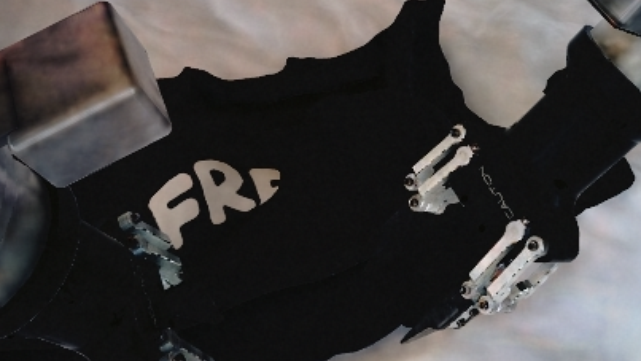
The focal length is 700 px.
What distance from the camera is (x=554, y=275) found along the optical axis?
0.473 meters

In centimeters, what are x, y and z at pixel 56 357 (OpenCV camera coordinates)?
(-17.0, 11.4, 45.5)

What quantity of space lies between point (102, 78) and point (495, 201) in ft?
0.765

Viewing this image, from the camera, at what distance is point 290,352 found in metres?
0.457

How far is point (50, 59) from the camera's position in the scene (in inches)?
8.07

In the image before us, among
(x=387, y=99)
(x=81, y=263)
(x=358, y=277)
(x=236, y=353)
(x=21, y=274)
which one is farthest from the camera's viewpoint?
(x=387, y=99)

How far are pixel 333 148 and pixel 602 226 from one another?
0.212 meters

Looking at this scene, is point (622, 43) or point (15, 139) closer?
point (15, 139)

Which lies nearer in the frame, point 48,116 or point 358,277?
point 48,116

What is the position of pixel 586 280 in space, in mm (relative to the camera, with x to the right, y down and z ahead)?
(180, 68, 469)

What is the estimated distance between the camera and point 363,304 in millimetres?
473

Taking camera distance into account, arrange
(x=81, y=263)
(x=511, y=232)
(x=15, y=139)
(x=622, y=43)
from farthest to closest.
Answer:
(x=511, y=232), (x=622, y=43), (x=81, y=263), (x=15, y=139)

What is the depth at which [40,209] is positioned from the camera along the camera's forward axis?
237 millimetres

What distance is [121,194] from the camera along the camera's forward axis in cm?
51.5

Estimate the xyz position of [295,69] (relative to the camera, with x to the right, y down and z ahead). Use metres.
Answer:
(-0.024, -0.104, 0.656)

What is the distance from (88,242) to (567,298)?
321 millimetres

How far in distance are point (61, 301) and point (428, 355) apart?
0.838ft

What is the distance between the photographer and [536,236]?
1.117 feet

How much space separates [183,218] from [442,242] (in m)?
0.184

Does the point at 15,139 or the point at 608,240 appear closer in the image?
the point at 15,139

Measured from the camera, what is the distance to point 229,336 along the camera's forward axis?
46.2 cm

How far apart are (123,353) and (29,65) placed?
0.439ft

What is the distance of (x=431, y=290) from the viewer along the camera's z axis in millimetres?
472
